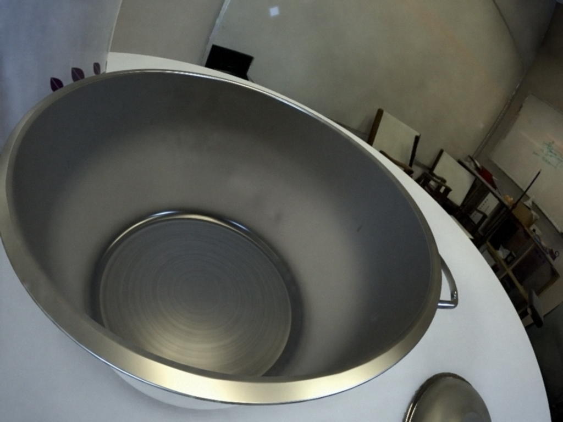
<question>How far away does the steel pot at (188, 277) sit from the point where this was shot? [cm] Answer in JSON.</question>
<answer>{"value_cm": 9.0}</answer>
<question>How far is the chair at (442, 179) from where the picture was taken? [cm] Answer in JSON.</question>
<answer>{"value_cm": 135.4}</answer>
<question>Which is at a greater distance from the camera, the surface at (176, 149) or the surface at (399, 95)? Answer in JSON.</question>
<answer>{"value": "surface at (399, 95)"}</answer>
